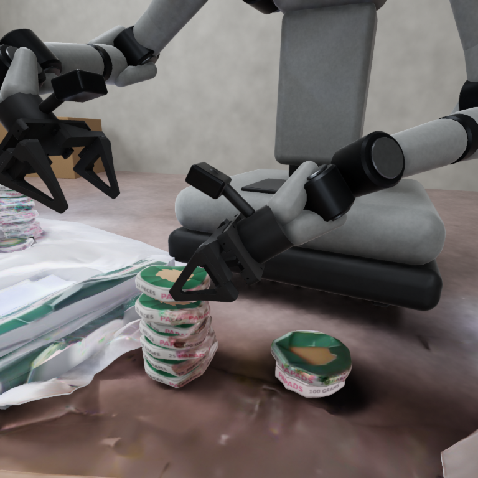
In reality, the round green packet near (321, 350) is 103 millimeters wide.
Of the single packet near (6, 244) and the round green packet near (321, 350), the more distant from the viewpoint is the single packet.
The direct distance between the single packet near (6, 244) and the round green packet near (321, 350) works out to 813 millimeters.
